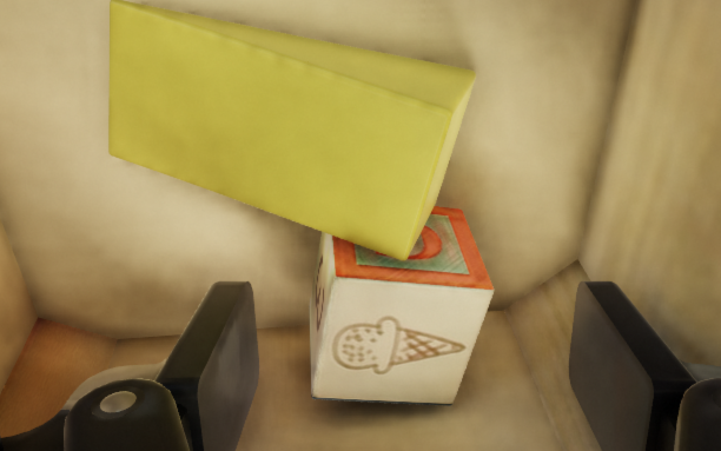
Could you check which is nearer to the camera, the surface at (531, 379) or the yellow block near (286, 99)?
yellow block near (286, 99)

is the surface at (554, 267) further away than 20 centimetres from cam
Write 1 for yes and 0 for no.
0

